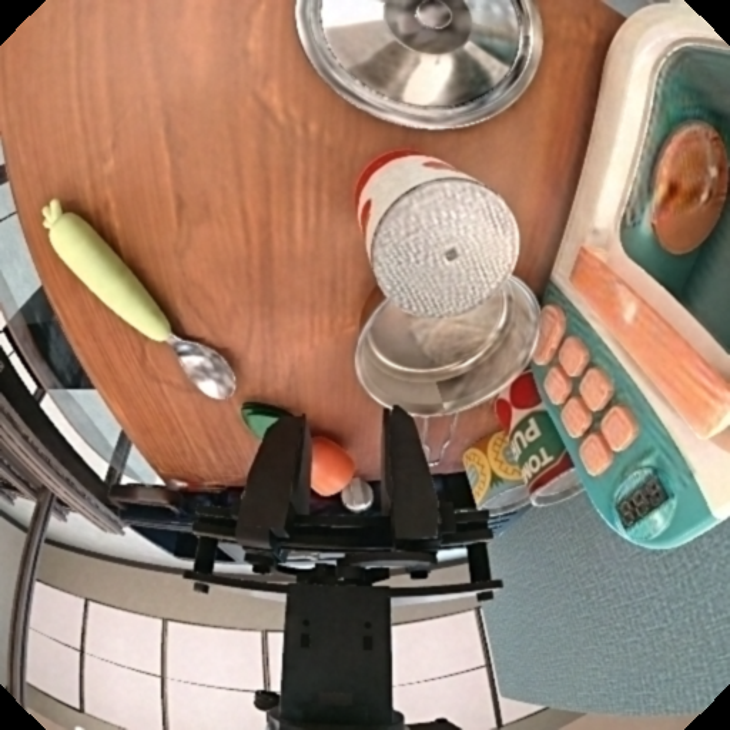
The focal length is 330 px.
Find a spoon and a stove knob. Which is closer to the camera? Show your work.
Spoon: pixel (217, 375), depth ≈ 18.5 cm
Stove knob: pixel (362, 494), depth ≈ 28.1 cm
Depths: 18.5 < 28.1
Closer to the camera: spoon
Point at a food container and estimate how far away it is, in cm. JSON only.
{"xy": [434, 225], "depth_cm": 8.2}
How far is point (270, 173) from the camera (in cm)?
11.8
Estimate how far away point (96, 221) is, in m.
0.11
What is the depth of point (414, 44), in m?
0.08
